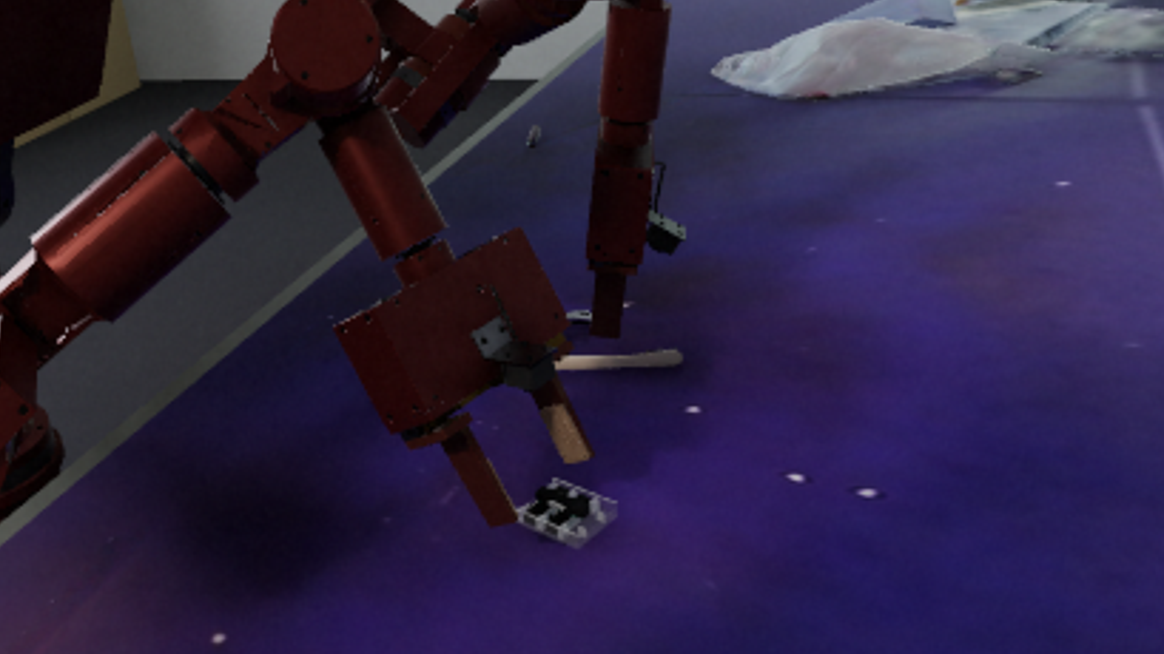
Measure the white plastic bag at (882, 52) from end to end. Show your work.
True size: about 35.3 cm
Edge pixels: (716, 76), (990, 37)
Size in pixels = sqrt((990 - 716)^2 + (76 - 37)^2) = 277 px
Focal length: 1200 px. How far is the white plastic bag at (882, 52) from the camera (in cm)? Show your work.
Distance from the camera = focal length * true size / size in pixels = 1200 * 35.3 / 277 = 152.9 cm
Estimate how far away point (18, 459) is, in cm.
99.2
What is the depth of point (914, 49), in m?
1.562
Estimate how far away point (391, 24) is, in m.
1.101
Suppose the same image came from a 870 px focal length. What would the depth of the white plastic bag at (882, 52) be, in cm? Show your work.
Distance from the camera = focal length * true size / size in pixels = 870 * 35.3 / 277 = 110.9 cm
